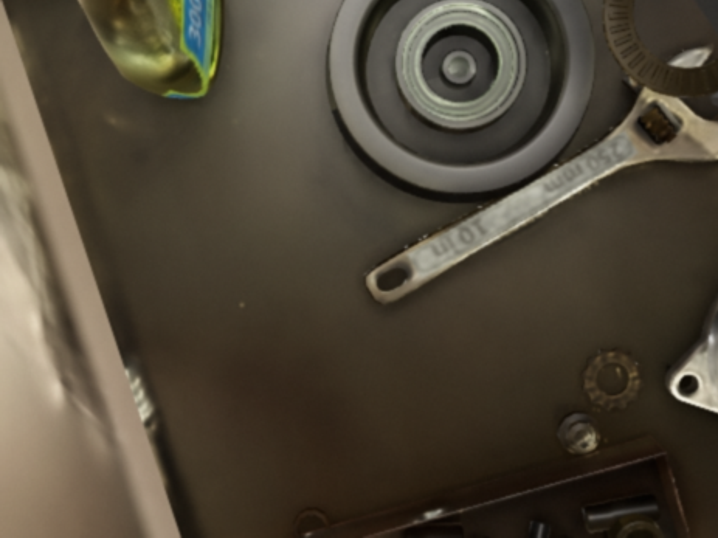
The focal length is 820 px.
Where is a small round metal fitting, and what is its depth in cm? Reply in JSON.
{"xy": [576, 431], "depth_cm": 46.0}
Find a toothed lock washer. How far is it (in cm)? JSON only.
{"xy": [596, 393], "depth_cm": 46.8}
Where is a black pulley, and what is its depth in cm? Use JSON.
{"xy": [448, 51], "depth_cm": 44.7}
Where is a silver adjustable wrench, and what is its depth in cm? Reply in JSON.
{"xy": [436, 248], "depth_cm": 45.9}
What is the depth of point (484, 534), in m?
0.475
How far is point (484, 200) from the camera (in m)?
0.451
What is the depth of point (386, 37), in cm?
44.5
